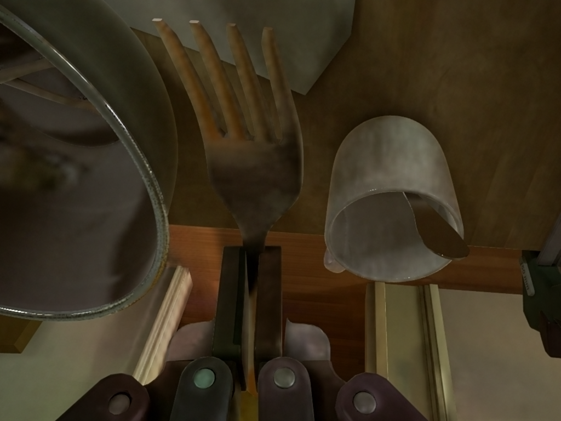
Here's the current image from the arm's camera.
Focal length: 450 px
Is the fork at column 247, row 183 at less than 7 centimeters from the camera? No
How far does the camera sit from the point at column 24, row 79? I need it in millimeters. The z-distance from the camera to the point at column 24, row 79 is 348 millimeters.
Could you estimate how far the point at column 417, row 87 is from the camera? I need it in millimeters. The camera is separated from the point at column 417, row 87 by 309 millimeters.
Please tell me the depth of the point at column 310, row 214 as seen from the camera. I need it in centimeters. The camera is separated from the point at column 310, row 214 by 40.4 centimeters.
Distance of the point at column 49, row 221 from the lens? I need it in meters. From the viewpoint of this photo, the point at column 49, row 221 is 0.379 meters away.
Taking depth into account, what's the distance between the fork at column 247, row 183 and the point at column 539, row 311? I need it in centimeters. A straight line from the fork at column 247, row 183 to the point at column 539, row 311 would be 36.6 centimeters long.
